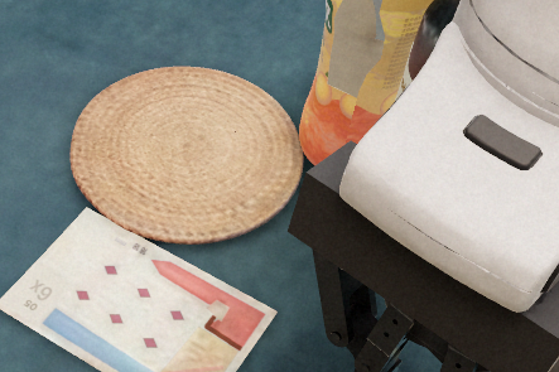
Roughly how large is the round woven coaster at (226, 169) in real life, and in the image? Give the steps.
True size ≈ 15.4 cm
Edges: (70, 155), (302, 155)
Size in the image = 302 − 70 = 232 px
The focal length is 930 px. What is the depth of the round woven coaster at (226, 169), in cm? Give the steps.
Distance from the camera = focal length × true size ÷ size in the image = 930 × 15.4 ÷ 232 = 61.7 cm
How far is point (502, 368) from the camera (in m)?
0.270
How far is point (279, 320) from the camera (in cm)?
55.6
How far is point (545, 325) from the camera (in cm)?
25.4
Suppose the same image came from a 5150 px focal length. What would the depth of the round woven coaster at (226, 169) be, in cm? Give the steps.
Distance from the camera = focal length × true size ÷ size in the image = 5150 × 15.4 ÷ 232 = 341.9 cm
